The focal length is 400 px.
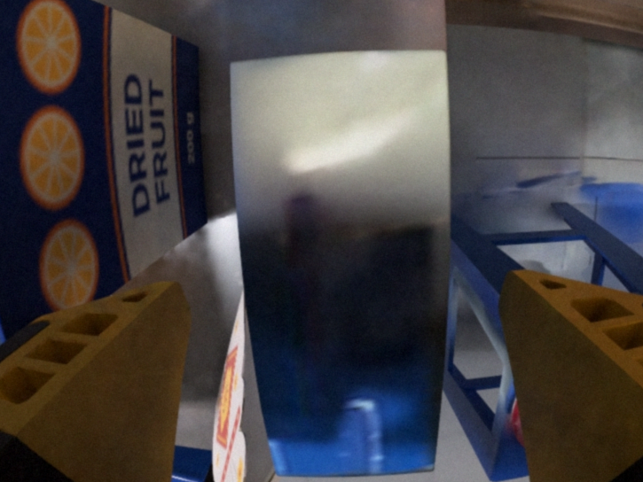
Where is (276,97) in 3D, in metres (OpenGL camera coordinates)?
(-0.010, 0.030, -0.080)

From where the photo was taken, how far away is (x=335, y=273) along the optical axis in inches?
3.56

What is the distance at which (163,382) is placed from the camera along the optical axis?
0.284 feet

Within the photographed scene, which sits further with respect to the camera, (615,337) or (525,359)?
(525,359)

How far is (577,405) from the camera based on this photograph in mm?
59

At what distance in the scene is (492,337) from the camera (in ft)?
1.66

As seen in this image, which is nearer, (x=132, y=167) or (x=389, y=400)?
(x=389, y=400)

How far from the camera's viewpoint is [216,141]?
0.23 meters

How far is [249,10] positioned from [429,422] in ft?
0.74

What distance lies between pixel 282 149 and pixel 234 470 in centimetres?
14.3

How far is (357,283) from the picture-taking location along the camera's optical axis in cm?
9.1

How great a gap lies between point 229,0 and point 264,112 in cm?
17.6

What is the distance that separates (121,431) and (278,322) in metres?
0.04

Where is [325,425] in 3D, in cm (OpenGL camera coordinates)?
(0.0, -5.1, -10.4)

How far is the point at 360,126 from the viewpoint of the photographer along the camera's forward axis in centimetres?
8.1

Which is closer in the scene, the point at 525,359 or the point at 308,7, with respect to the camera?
the point at 525,359

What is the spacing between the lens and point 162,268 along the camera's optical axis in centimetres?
25.8
